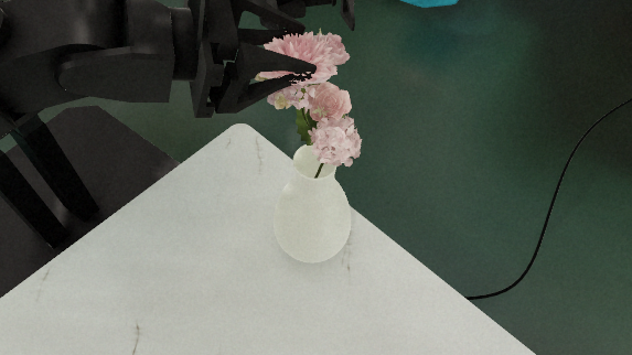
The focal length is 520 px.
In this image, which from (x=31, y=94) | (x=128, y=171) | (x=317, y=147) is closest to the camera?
(x=31, y=94)

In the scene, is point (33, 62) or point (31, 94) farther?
point (31, 94)

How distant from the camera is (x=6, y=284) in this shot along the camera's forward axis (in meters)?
1.235

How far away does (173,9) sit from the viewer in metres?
0.399

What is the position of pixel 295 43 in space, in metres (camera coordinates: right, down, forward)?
(-0.018, -0.116, 0.453)

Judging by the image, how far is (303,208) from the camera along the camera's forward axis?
2.172ft

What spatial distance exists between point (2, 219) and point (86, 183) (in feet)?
0.706

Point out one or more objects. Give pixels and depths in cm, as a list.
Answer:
- pink artificial flower bouquet (334, 146): 48.1 cm

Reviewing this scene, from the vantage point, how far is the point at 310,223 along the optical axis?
672 millimetres

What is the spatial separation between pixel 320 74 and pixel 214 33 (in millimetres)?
103

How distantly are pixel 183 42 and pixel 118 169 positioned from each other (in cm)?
112.4

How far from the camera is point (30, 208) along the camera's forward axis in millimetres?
1151

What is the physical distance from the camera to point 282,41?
468 millimetres

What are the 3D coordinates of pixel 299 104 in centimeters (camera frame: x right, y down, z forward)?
(-1.5, -6.5, 46.1)

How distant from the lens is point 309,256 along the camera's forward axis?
2.363ft

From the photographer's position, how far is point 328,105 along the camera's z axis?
495mm

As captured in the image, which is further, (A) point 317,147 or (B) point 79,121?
(B) point 79,121

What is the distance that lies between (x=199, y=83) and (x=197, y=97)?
0.013m
